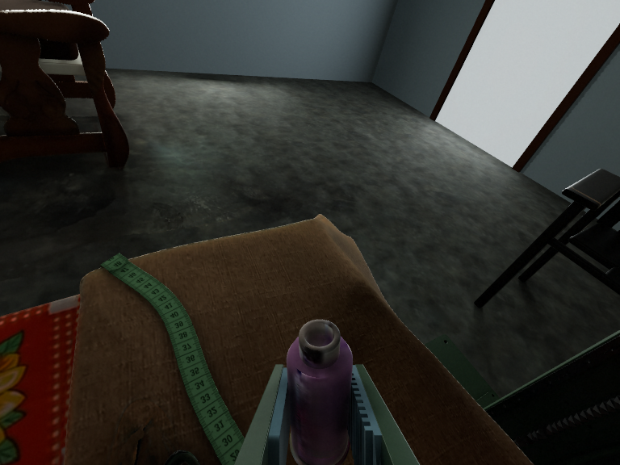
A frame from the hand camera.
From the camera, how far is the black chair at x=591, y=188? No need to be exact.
102 cm
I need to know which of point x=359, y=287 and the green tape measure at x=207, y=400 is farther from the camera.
point x=359, y=287
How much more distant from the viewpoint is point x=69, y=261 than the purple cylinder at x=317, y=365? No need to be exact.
99 cm
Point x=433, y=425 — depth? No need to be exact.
23 cm
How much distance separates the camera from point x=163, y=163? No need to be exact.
165 cm
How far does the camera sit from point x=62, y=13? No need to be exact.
109 cm
